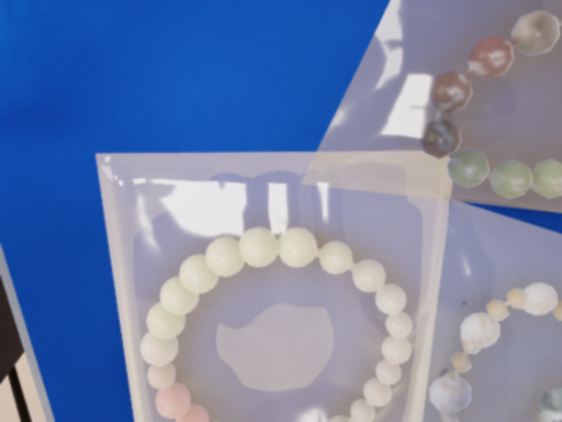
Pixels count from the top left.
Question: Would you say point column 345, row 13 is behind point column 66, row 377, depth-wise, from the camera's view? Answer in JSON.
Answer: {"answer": false}

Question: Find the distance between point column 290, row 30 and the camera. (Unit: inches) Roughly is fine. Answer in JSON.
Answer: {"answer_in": 4}

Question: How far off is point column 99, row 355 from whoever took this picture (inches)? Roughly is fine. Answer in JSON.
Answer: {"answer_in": 5}

